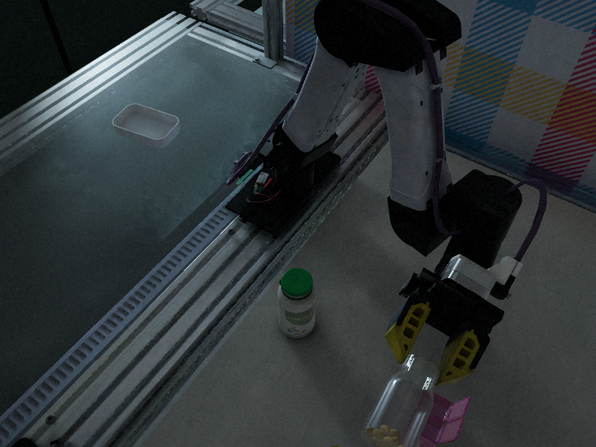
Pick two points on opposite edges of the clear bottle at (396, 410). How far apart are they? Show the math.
Actual span: about 5.0 cm
Edge pixels: (376, 401), (425, 424)
Span in pixels = sqrt((425 - 376)^2 + (424 - 401)^2) = 54 px
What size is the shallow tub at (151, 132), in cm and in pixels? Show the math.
Actual span: about 11.6 cm
Edge pixels: (116, 115), (176, 135)
Span in pixels = sqrt((176 - 116)^2 + (135 - 115)^2) = 63 px
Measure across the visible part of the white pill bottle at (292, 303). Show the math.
Actual span: about 4.8 cm
Edge pixels: (277, 303), (315, 303)
Span in pixels = 315 - 277 = 38 px
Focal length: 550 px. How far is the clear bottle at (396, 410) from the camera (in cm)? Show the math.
Depth = focal length * actual span / span in pixels = 550 * 5.0 / 54 = 50.9 cm
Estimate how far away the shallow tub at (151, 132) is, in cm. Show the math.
Depth = focal length * actual span / span in pixels = 550 * 11.6 / 63 = 101.3 cm
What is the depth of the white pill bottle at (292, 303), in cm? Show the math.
Depth = focal length * actual span / span in pixels = 550 * 4.8 / 38 = 69.5 cm
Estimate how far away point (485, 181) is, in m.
0.592
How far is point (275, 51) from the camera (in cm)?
112.9
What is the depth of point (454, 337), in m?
0.595
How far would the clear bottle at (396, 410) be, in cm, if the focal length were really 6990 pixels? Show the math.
Depth = focal length * actual span / span in pixels = 6990 * 5.0 / 54 = 647.2 cm
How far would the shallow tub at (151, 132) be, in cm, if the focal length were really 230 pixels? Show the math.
Depth = focal length * actual span / span in pixels = 230 * 11.6 / 63 = 42.3 cm
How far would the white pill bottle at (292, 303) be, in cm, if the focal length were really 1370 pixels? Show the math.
Depth = focal length * actual span / span in pixels = 1370 * 4.8 / 38 = 173.1 cm
